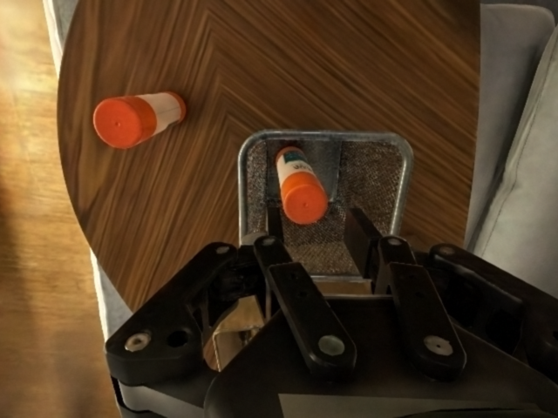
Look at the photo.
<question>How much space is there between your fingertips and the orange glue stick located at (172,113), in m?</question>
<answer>0.134 m.</answer>
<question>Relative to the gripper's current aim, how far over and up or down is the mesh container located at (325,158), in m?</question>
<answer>0.031 m right, 0.008 m up.</answer>
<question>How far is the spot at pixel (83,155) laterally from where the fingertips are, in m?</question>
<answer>0.193 m left.</answer>
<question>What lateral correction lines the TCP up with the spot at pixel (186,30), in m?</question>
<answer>0.088 m left.</answer>
